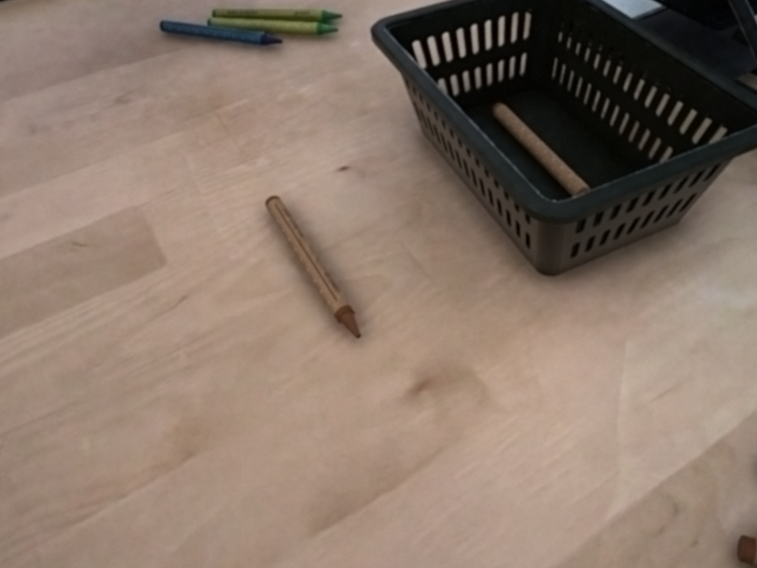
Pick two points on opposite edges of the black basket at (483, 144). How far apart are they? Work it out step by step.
Actual size ≈ 11.0 cm
Edges: (460, 178), (644, 25)
Size in the image = √((644 - 460)² + (178 - 25)²) = 239 px
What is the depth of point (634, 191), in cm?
20.9
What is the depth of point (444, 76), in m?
0.324
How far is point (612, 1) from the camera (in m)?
0.388
